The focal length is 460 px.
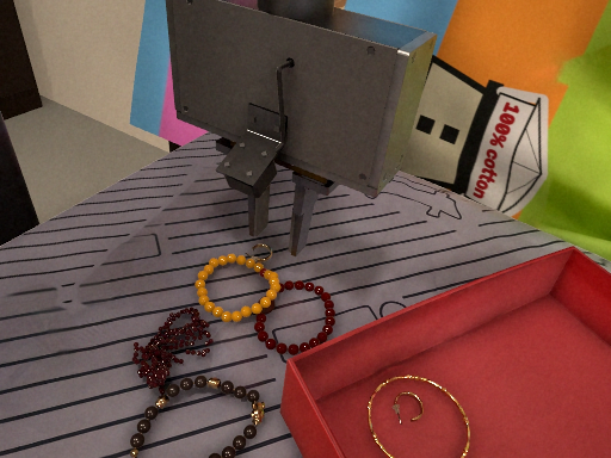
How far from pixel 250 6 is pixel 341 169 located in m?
0.101

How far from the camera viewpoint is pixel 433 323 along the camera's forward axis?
11.93 inches

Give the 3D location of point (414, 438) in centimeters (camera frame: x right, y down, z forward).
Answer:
(6.4, 12.3, 26.8)

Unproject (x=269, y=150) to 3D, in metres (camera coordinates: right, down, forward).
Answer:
(-0.022, -0.046, 0.272)

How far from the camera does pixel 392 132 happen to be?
0.781 ft

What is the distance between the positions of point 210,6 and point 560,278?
1.052 ft

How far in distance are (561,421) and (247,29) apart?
0.302 metres

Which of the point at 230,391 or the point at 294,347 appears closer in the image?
the point at 230,391

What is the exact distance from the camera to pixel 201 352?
0.294 metres

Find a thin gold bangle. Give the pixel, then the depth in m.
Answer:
[446,394], 0.287 m

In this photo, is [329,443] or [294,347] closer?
[329,443]

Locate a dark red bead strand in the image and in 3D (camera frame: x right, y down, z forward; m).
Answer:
[152,383], at (-0.090, 0.090, 0.267)

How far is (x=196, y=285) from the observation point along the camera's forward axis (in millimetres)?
338

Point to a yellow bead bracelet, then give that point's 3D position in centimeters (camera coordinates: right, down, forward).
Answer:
(227,316), at (-5.5, 6.1, 31.9)

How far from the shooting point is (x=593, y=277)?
1.102 ft

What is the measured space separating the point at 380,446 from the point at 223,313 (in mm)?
134

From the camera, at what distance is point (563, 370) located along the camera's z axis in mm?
317

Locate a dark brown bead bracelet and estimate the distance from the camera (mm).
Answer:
[139, 437], 249 mm

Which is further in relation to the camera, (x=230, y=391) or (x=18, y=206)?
(x=18, y=206)

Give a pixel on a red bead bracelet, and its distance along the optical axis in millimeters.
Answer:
(313, 344), 309 millimeters

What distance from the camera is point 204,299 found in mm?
328

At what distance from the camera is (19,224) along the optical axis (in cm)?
44.6
